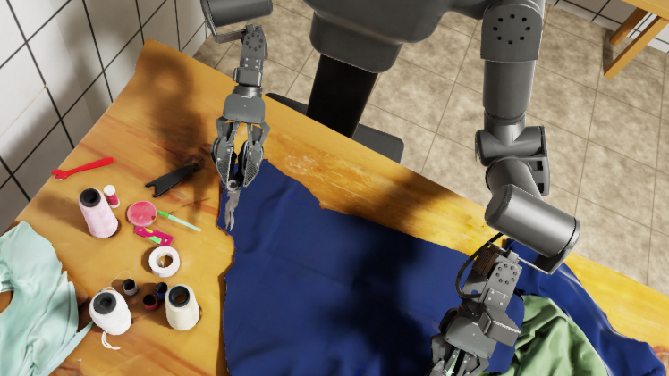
Find the real distance, not the image one, between the pink thread cone @ (105, 228) and the mint fabric @ (32, 337). [inches] Number only.
8.5
the depth at the pink thread cone @ (105, 228)? [inches] Number only.
36.6
Identify the one closer to the camera: the white thread cone @ (105, 302) or the black notched tapered slab @ (170, 179).
white thread cone
Next, the distance between the cream thread cone @ (179, 318) and the black notched tapered slab @ (170, 179). [inches] Number only.
12.3
Would you say the cream thread cone @ (179, 318) or the spot at (185, 52) is farther from the camera?
spot at (185, 52)
Report the depth value at the spot at (331, 79). [inches] Number only.
51.3
